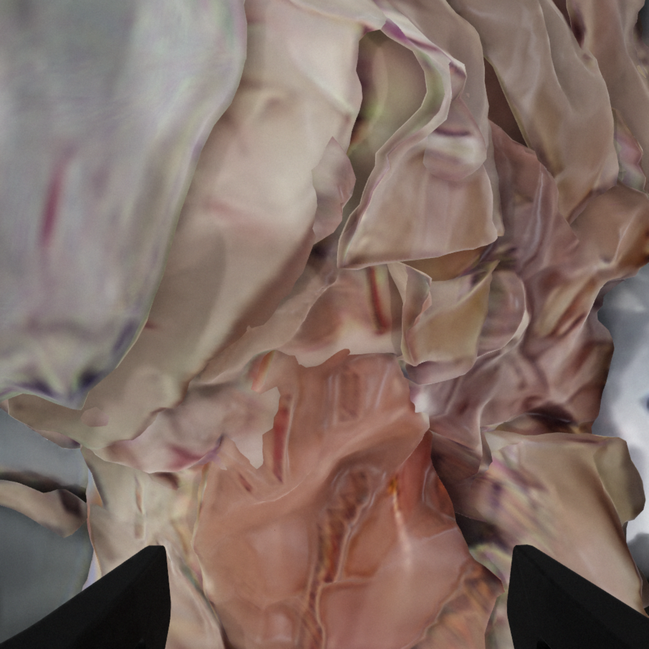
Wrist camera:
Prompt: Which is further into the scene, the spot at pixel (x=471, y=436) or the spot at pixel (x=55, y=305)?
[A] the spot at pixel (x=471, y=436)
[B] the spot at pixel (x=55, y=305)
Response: [A]

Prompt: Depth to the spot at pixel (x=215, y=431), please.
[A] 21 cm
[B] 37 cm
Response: [A]

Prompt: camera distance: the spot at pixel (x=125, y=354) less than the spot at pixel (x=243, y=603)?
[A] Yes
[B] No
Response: [A]

